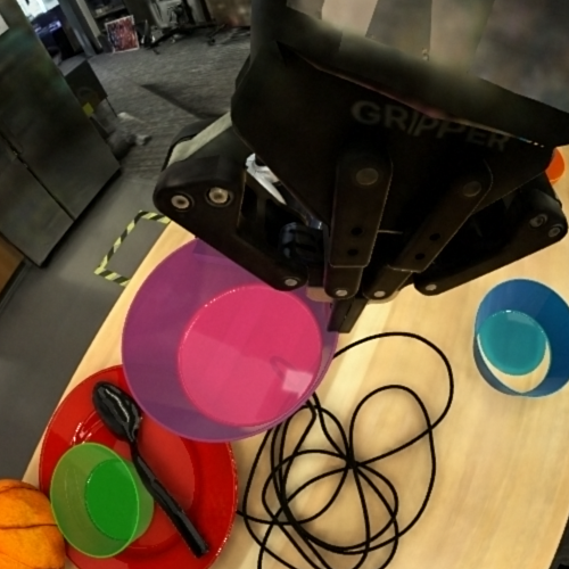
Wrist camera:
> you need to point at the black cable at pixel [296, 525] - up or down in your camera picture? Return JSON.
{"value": "down"}
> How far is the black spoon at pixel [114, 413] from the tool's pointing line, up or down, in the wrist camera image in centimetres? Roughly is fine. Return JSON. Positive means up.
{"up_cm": -2}
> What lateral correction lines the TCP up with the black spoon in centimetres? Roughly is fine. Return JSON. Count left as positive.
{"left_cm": 20}
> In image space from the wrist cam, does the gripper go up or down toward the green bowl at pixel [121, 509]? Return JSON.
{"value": "down"}
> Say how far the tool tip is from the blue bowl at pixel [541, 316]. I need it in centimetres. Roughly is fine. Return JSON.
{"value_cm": 29}
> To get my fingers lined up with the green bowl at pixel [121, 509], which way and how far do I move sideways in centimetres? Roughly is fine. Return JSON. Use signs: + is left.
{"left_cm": 19}
